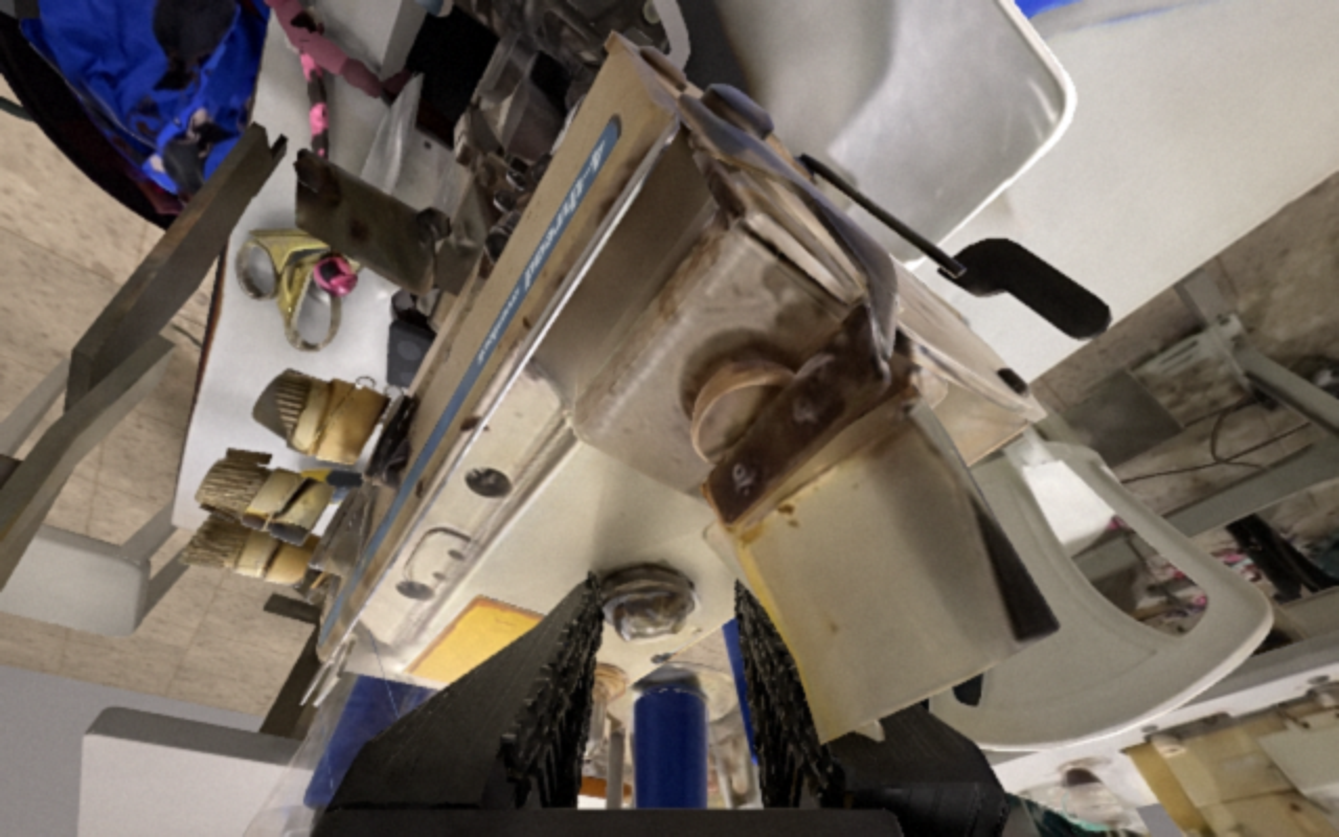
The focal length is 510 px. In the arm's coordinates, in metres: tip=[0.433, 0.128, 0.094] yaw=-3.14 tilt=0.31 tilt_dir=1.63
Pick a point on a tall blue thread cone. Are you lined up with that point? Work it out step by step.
Tall blue thread cone: pixel (683, 748)
Going straight down, the gripper lands at: (669, 583)
Error right in the image: about 0.014 m
Error up in the image: about -0.377 m
Image right, in the arm's axes = (cos(yaw), sin(yaw)) = (cos(-3.14), sin(-3.14)) = (-1.000, -0.002)
Image up, in the arm's axes = (-sin(yaw), cos(yaw)) = (0.002, -1.000)
Move = error right * image right + error up * image up = 0.014 * (-1.000, -0.002) + (-0.377) * (0.002, -1.000) = (-0.015, 0.377) m
Goal = tip + move = (0.433, 0.128) + (-0.015, 0.377) = (0.418, 0.505) m
Length of the move = sqrt((-0.015)^2 + 0.377^2) = 0.377 m
Lined up (within 0.02 m)? 0.377 >= 0.02, so no
